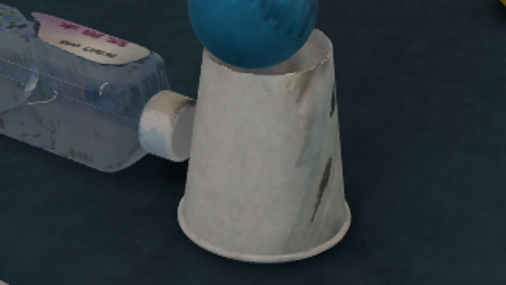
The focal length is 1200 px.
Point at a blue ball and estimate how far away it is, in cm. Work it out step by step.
Position in the image: (257, 2)
Edge pixels: (188, 3), (317, 3)
Apparent span = 317 - 188 = 129 px
Physical span ~ 5.0 cm
Depth = focal length * physical span / apparent span = 1200 * 5.0 / 129 = 46.5 cm
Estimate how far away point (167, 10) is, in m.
0.704
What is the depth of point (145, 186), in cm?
54.4
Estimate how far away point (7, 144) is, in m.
0.569
